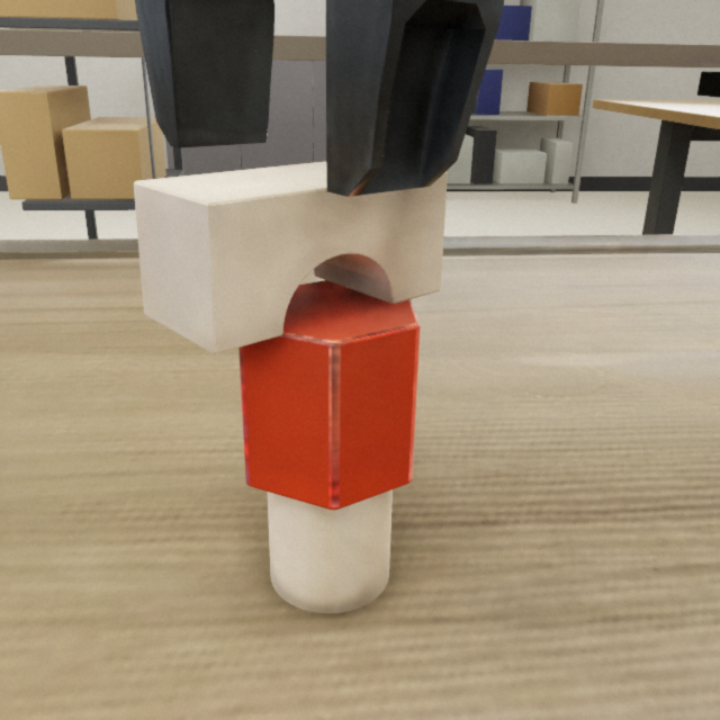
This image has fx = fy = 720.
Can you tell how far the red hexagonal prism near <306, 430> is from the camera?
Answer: around 15 cm
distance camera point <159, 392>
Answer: around 29 cm
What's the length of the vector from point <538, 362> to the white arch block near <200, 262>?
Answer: around 22 cm
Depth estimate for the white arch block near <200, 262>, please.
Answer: around 13 cm
